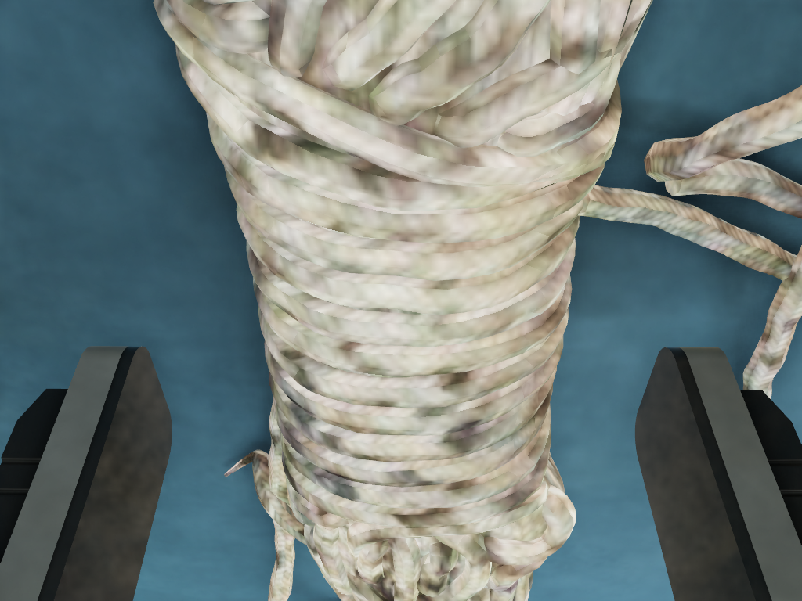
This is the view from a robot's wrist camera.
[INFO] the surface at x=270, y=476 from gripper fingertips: 5.5 cm
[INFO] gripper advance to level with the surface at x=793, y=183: 1.3 cm
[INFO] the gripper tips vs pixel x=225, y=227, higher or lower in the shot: lower
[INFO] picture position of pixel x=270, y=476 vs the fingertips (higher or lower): lower
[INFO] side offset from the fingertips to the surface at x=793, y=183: 5.0 cm to the right
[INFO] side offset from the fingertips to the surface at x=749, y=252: 4.6 cm to the right
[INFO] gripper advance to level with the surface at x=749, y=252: 0.9 cm
